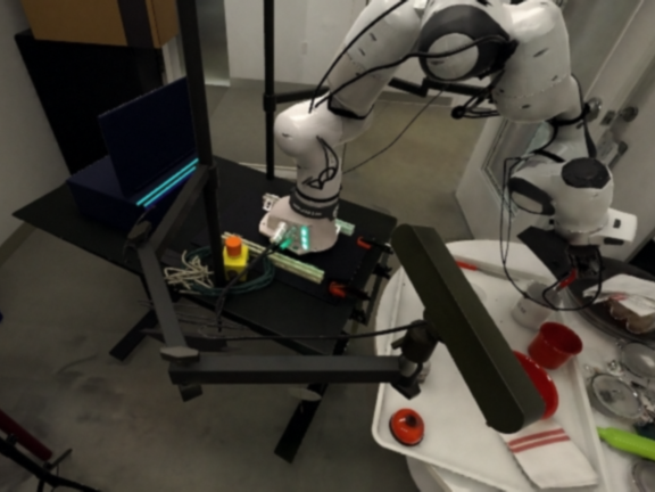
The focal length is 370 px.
(1) From where this photo was taken, how far away is the steel pot at pixel 590,393 (cm)?
Solution: Roughly 89 centimetres.
(2) For this image, determine the depth of the point at 237,171. Report lengths in cm.
Solution: The camera is 134 centimetres from the point at 237,171.
(3) what is distance of the red cup at pixel 547,351 to the camera
Report lengths in cm.
Solution: The depth is 92 centimetres.
(4) From the viewpoint of this shot, is the point at 430,201 under 600 centimetres away? (yes/no)
Solution: yes
(5) Nearer to camera: the point at 390,35, or the point at 127,486?
Solution: Going with the point at 390,35.
(6) Judge whether the point at 414,313 lies more than 200 centimetres away from the camera. (yes/no)
Solution: no
(7) Which object has the greater depth, the point at 116,399 or the point at 506,238?
Solution: Looks like the point at 506,238.
